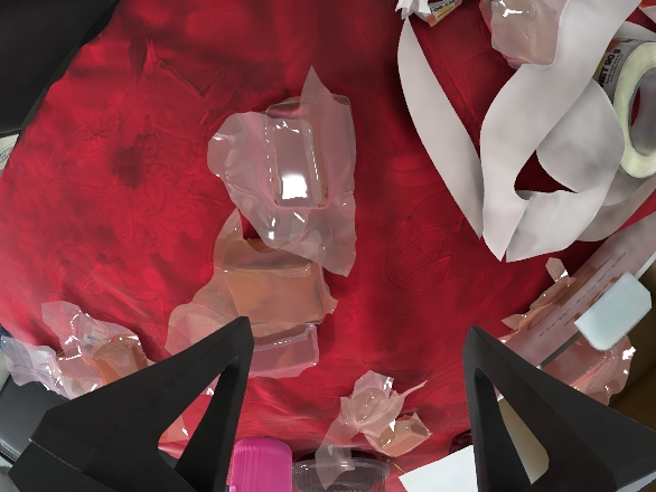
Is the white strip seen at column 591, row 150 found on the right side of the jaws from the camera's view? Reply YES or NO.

YES.

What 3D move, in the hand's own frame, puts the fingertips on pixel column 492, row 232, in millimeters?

Right: 97 mm; down: 20 mm; forward: 129 mm.

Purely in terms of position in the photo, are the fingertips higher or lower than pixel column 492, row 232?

Lower.

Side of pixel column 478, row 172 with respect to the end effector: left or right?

Right.

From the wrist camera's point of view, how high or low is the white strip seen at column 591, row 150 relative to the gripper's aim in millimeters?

Up: 55 mm.

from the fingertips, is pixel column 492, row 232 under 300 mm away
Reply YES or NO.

YES.

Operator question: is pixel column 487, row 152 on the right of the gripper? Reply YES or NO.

YES.

